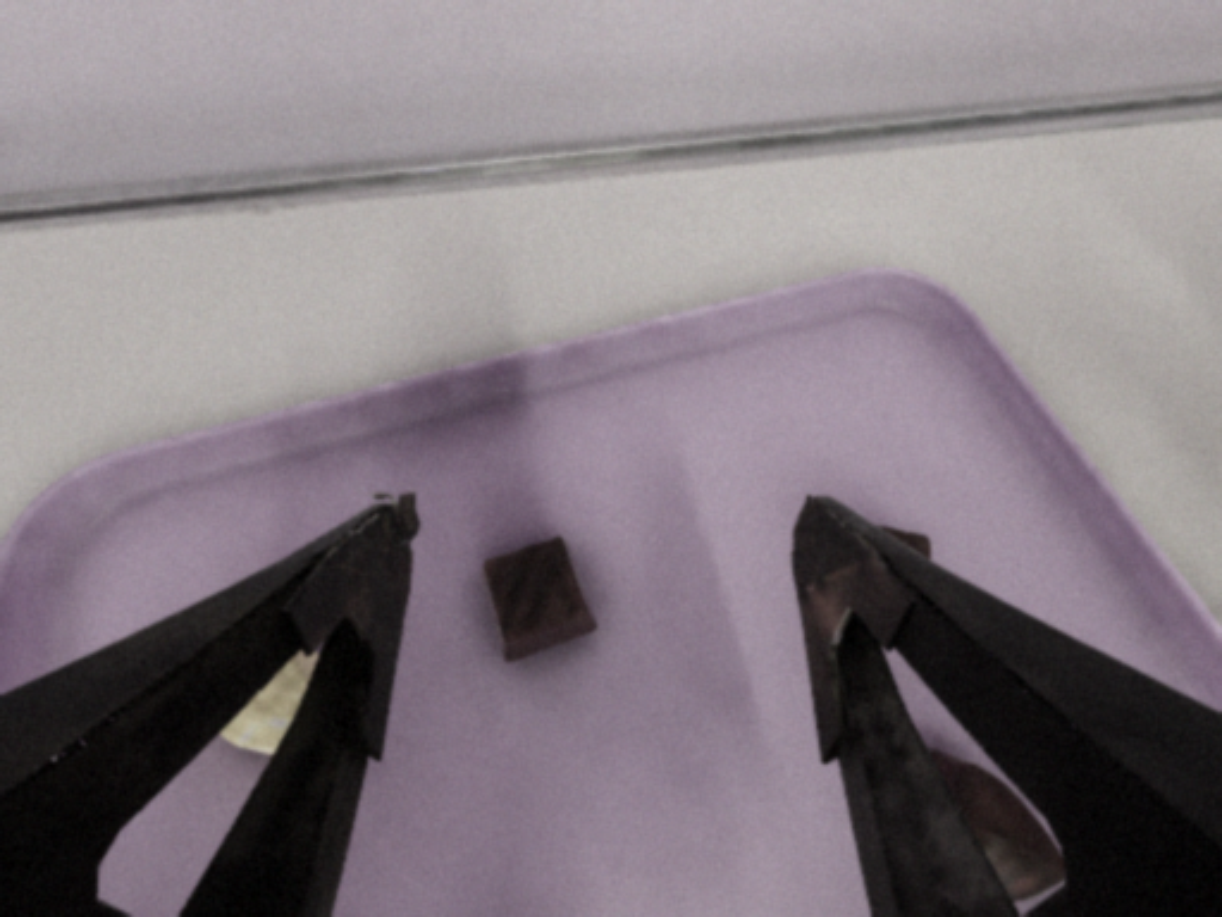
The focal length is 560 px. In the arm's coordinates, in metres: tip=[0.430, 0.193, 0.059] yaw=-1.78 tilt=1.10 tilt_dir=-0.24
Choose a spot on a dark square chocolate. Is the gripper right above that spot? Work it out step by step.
Dark square chocolate: at (550, 612)
Spot straight below the gripper: (600, 600)
Error right in the image ≈ -0.013 m
Error up in the image ≈ -0.007 m
Image right, in the arm's axes = (cos(yaw), sin(yaw)) = (cos(-1.78), sin(-1.78)) = (-0.208, -0.978)
Image up, in the arm's axes = (-sin(yaw), cos(yaw)) = (0.978, -0.208)
Move = error right × image right + error up × image up = -0.013 × (-0.208, -0.978) + (-0.007) × (0.978, -0.208) = (-0.004, 0.014) m
Goal = tip + move = (0.430, 0.193) + (-0.004, 0.014) = (0.426, 0.207) m
Distance to move = √((-0.004)² + 0.014²) = 0.015 m
Lined up (within 0.02 m)? 0.015 < 0.02, so yes
